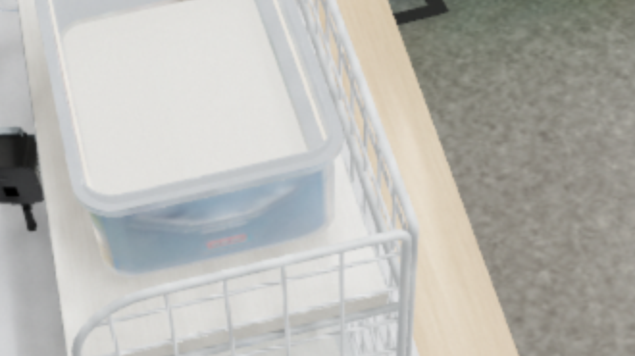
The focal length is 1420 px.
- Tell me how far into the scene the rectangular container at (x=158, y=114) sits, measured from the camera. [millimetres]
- 727 mm
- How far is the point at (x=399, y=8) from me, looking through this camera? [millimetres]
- 1917 mm
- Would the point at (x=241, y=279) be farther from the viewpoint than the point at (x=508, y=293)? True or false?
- false
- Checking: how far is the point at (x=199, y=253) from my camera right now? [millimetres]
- 656 mm
